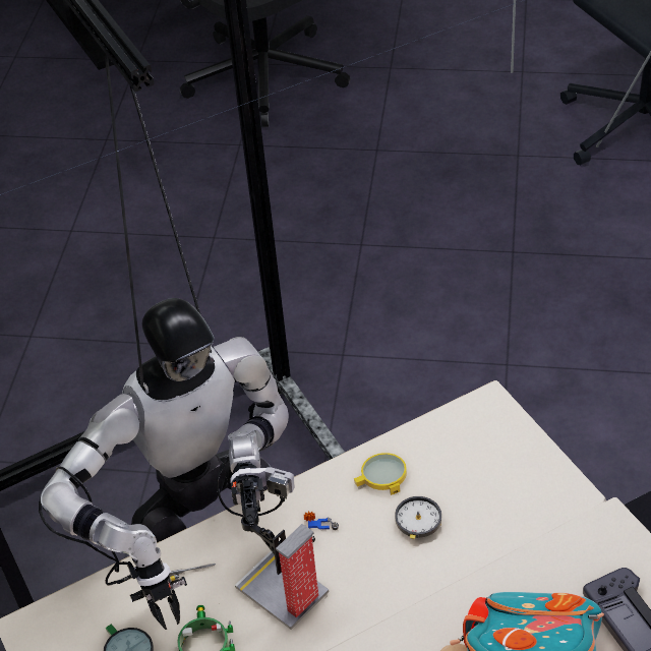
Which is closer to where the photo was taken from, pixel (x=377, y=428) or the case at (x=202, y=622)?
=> The closer one is the case at (x=202, y=622).
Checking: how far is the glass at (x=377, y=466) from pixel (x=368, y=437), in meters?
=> 1.07 m or so.
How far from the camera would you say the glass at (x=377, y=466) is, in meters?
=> It's about 2.87 m away.
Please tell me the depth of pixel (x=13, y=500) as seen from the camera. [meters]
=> Maybe 3.87 m.
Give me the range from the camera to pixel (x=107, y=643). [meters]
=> Close to 2.61 m.
